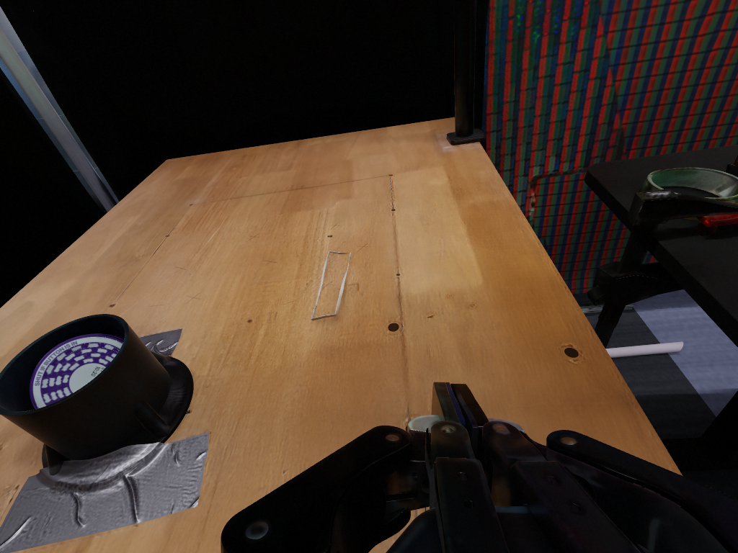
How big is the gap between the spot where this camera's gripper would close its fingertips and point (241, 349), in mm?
210

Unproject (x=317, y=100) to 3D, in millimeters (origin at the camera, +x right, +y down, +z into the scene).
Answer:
(-107, -365, 776)

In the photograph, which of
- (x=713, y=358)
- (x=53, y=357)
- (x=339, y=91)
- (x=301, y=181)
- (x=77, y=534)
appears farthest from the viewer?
(x=713, y=358)

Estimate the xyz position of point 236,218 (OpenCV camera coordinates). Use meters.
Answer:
(-0.181, -0.079, 0.510)

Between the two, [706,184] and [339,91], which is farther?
[339,91]

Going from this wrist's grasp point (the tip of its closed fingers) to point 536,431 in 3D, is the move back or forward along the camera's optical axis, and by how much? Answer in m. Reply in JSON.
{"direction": "forward", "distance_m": 0.064}

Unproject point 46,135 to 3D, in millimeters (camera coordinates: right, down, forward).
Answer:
(-637, -278, 739)

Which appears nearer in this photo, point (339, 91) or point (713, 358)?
point (339, 91)

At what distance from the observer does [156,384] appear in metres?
0.267

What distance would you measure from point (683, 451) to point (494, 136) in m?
0.895

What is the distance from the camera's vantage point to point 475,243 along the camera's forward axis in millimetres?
385

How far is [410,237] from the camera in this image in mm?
412

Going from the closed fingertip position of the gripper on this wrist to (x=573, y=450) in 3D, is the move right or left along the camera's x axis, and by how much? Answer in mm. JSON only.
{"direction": "right", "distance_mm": 24}

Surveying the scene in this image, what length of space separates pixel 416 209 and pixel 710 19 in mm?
906

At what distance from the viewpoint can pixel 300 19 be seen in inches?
27.14

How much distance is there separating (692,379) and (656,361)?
96mm

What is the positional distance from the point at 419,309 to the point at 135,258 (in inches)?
14.47

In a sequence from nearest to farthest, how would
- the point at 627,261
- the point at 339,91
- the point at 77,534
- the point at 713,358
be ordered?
the point at 77,534 < the point at 627,261 < the point at 339,91 < the point at 713,358

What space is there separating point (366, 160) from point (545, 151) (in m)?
0.631

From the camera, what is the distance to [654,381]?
1.146 meters

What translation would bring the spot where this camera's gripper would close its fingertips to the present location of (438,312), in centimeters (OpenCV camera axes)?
(2.4, -2.6, 15.4)

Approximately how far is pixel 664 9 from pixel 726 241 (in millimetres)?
757

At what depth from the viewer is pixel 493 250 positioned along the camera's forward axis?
37.2 centimetres

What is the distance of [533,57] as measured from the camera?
86.3 cm

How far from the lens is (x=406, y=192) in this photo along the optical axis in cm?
49.5

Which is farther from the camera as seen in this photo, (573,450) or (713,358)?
(713,358)

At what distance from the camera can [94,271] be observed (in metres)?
0.456
